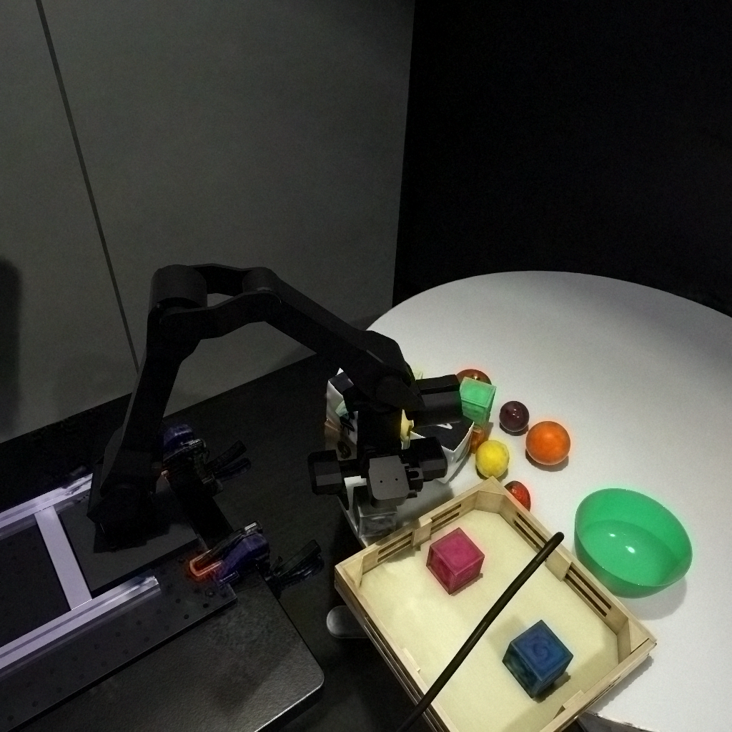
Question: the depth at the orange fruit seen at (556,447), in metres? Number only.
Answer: 1.00

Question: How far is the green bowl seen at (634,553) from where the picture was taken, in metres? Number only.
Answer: 0.91

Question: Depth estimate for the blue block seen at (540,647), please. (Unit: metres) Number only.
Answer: 0.76

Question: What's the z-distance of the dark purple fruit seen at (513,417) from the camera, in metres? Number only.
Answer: 1.07

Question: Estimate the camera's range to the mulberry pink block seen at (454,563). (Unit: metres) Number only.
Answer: 0.84

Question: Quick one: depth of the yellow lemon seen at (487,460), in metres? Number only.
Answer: 0.99

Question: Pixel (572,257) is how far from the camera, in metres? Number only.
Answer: 1.73

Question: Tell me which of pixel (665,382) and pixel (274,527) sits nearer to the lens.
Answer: pixel (665,382)

